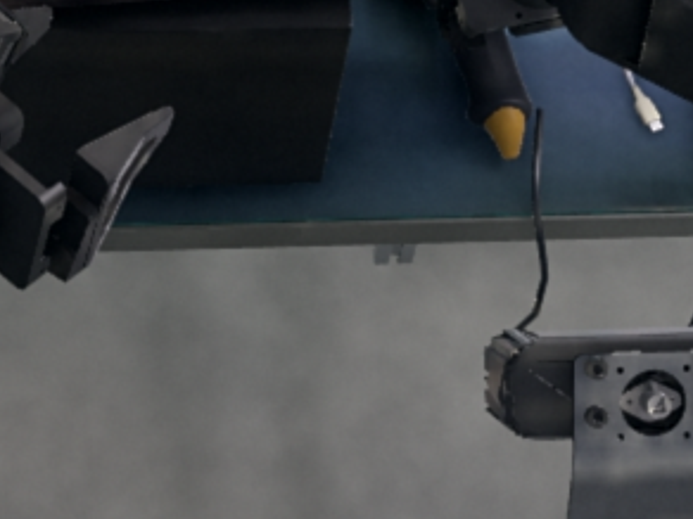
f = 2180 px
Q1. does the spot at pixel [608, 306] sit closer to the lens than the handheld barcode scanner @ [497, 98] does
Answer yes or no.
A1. No.

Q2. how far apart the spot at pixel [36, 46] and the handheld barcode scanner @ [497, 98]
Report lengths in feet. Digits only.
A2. 1.0

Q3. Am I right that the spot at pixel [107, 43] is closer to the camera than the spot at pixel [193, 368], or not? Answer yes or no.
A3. Yes.

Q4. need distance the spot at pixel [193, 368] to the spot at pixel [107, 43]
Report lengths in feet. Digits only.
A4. 3.4

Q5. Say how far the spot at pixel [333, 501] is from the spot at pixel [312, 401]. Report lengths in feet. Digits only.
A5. 0.4

